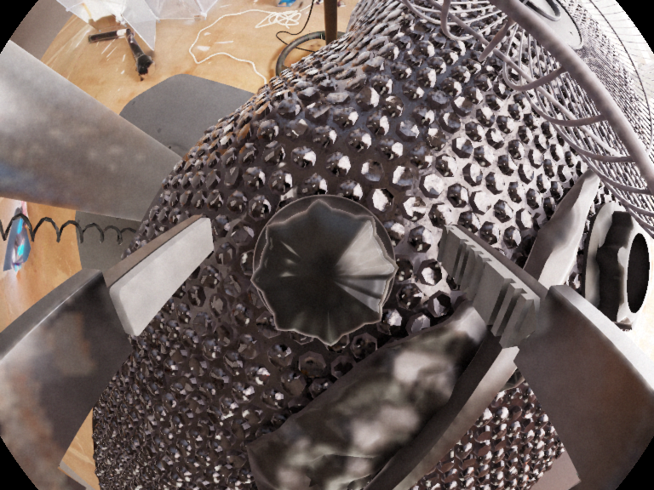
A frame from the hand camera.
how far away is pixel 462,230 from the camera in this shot 72 millimeters
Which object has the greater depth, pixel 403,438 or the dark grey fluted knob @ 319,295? pixel 403,438
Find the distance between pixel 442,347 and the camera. 80 millimeters
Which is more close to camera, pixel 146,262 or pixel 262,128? pixel 146,262
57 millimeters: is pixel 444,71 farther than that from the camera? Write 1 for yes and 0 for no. 1
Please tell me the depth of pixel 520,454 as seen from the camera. 89 millimeters
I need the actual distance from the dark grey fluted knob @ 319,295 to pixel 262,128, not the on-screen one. 73 millimeters
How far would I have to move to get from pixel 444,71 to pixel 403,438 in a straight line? 158 millimeters
